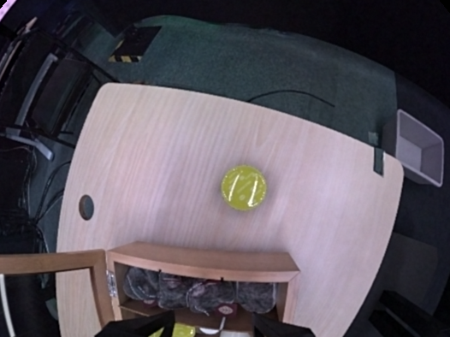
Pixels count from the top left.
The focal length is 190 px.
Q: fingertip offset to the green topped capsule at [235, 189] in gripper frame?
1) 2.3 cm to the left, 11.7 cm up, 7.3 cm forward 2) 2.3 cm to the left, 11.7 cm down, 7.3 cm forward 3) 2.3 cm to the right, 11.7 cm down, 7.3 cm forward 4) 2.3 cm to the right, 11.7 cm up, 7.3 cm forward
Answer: 4
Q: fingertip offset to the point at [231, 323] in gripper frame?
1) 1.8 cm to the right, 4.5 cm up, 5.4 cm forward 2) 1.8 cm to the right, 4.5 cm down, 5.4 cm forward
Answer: 2
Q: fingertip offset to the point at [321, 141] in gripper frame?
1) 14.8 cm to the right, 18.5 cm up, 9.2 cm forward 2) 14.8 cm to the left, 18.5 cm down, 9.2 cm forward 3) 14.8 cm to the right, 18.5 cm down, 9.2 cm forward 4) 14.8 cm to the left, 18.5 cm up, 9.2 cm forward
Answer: 1
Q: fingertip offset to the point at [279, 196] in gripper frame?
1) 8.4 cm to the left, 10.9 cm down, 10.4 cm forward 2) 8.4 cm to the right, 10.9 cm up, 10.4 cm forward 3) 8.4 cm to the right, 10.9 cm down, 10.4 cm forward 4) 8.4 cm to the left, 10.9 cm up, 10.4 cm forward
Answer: 2
